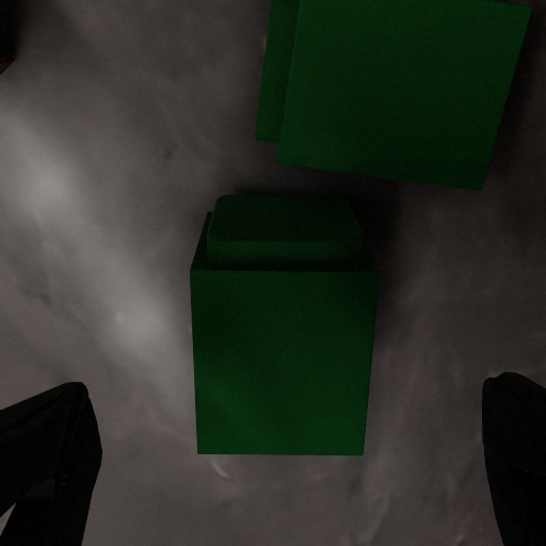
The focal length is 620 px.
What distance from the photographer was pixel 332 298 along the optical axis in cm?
10.5

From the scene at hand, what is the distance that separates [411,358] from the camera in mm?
147

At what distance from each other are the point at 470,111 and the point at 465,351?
61 mm

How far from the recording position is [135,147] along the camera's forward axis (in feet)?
0.417

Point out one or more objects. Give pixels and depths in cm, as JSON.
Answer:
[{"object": "green toy brick", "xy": [288, 360], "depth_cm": 11.0}]

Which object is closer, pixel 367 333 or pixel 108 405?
pixel 367 333

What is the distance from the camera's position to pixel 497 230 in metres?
0.135

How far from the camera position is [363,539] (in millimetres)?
171

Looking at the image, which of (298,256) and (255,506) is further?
(255,506)

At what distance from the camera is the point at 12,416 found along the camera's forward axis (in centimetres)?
7.6

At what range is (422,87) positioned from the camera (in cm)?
10.7

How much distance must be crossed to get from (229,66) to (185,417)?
8.4 centimetres

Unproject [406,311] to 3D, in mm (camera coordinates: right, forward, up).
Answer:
(31, 142, -9)

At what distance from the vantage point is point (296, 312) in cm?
10.6

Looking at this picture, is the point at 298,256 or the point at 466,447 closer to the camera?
the point at 298,256

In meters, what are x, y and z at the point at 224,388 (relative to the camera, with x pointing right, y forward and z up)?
(-0.009, 0.112, -0.021)

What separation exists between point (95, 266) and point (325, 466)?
0.078m

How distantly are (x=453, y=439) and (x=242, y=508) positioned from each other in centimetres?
5.9
